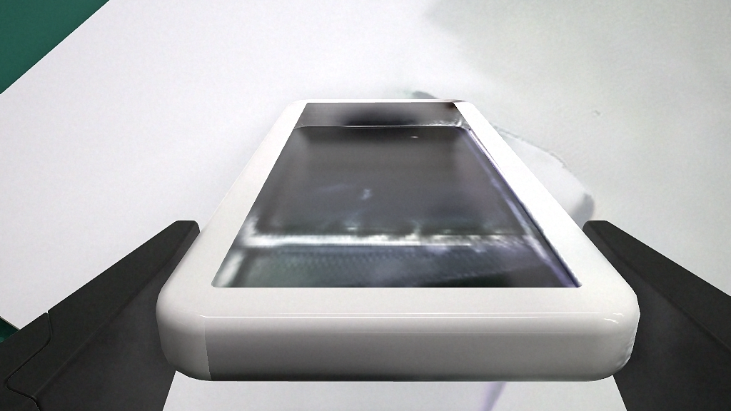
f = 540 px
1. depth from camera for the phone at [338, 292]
8.6 centimetres or so.
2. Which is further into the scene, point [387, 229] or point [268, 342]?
Farther: point [387, 229]
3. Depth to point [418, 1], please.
I'd say 28.2 centimetres.
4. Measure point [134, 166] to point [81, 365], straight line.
Straight line: 17.4 centimetres.
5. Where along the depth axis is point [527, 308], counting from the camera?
Close to 8.2 centimetres.
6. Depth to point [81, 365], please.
The camera is 7.3 centimetres from point [81, 365].
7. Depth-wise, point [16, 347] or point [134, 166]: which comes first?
Looks like point [16, 347].
